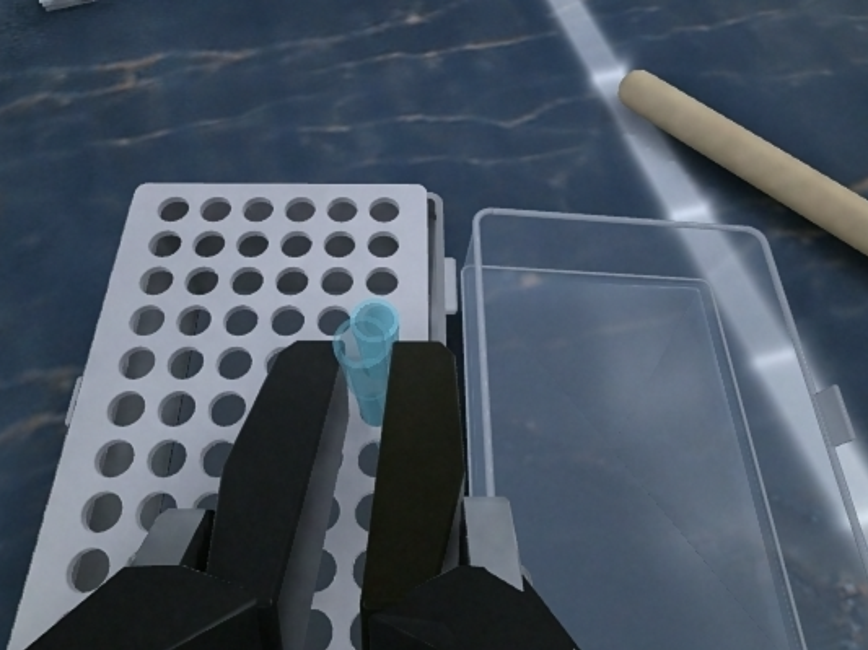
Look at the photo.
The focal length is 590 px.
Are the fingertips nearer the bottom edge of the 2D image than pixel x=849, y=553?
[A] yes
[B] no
[B]
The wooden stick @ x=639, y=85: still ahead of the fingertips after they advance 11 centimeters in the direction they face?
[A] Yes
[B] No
[A]
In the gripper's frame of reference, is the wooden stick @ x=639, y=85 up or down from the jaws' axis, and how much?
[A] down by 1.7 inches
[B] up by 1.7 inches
[B]
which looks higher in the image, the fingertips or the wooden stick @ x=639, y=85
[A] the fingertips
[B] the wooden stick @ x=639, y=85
[B]
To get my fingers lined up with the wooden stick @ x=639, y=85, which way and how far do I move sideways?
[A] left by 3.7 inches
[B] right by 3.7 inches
[B]
